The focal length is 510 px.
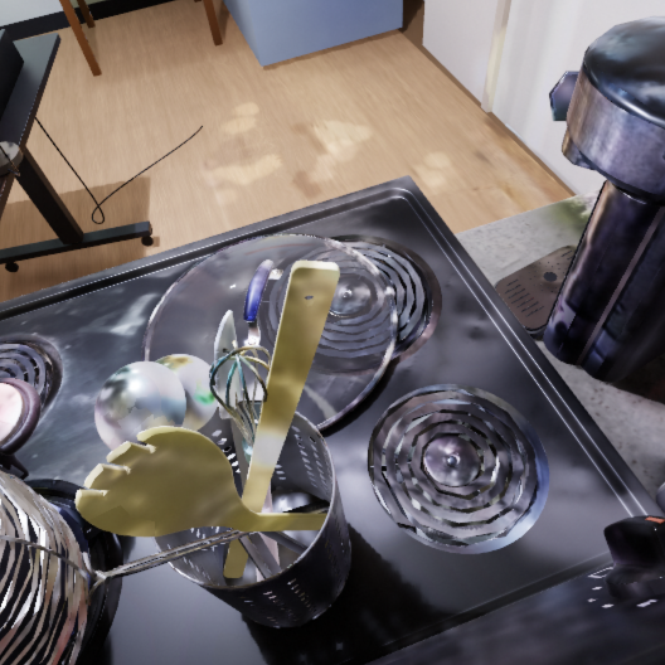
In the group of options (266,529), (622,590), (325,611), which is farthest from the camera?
(325,611)

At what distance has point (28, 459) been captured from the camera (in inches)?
21.46

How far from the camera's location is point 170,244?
6.857 ft

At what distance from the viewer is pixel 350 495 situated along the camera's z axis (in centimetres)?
49.2

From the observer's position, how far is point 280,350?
0.296 meters

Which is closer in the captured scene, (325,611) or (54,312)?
(325,611)

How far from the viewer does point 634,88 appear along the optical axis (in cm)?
39.0

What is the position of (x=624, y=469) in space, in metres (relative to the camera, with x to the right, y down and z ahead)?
(0.269, 0.126, 0.477)

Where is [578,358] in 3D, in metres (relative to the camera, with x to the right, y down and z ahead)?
(0.283, 0.030, 0.595)

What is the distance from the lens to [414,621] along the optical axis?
1.396ft

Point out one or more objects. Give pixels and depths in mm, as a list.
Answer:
- whisk [248,441]: 368 mm
- wire strainer skimmer [29,498]: 246 mm
- wooden slotted utensil [174,475]: 253 mm
- straight wooden utensil [287,378]: 308 mm
- stove knob [651,545]: 228 mm

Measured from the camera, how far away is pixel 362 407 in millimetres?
548

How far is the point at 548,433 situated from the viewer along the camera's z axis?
513 millimetres

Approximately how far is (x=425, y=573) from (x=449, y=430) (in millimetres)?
139

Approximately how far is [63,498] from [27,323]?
10.17 inches

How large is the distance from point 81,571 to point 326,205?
0.584 m

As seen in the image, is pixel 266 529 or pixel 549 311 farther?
pixel 549 311

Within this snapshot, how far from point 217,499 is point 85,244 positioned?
198.0 centimetres
